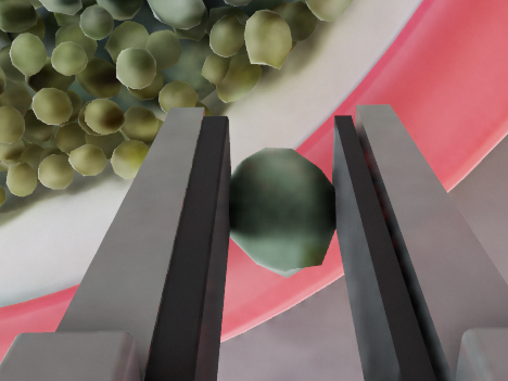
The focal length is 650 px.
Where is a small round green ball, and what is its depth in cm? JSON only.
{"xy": [277, 201], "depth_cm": 7.2}
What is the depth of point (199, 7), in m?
0.172
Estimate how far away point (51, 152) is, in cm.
20.0
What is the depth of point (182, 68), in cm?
19.2
